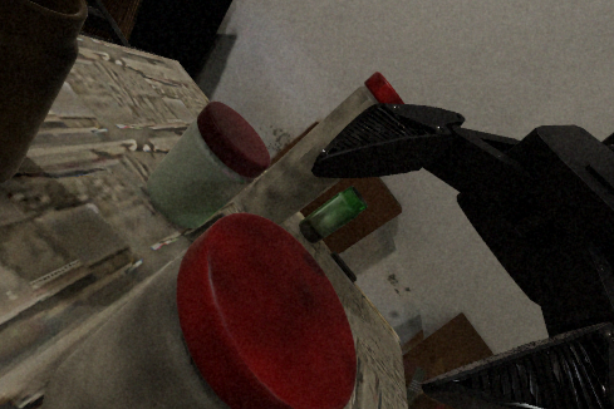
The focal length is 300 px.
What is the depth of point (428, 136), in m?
0.15
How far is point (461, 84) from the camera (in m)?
1.44
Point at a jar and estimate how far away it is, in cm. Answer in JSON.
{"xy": [155, 384], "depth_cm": 11.6}
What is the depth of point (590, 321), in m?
0.12
